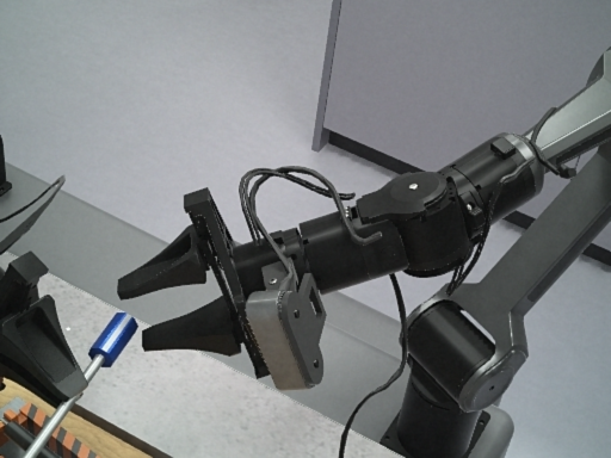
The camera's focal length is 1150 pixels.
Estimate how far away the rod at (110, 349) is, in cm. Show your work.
Physical span ≈ 2.1 cm
Edge pixels: (96, 339), (119, 356)
Span in the image = √((119 − 96)² + (356 − 339)²) = 29 px
Distance from the camera = focal length × physical span ÷ span in the image = 1150 × 2.1 ÷ 29 = 83.3 cm
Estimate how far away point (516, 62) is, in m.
2.204
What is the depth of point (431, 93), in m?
2.346
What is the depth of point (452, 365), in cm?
100.1
